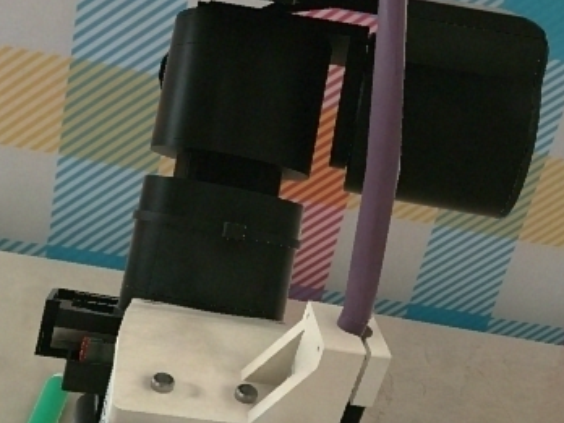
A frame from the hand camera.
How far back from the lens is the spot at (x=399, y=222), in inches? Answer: 26.7 inches
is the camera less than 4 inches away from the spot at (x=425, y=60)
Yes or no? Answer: no
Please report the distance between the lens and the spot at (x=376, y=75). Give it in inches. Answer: 5.9 inches
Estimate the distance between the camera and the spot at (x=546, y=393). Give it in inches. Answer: 22.7 inches
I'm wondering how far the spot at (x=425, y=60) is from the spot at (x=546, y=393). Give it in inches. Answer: 17.1 inches
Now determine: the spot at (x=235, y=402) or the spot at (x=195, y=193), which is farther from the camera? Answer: the spot at (x=195, y=193)
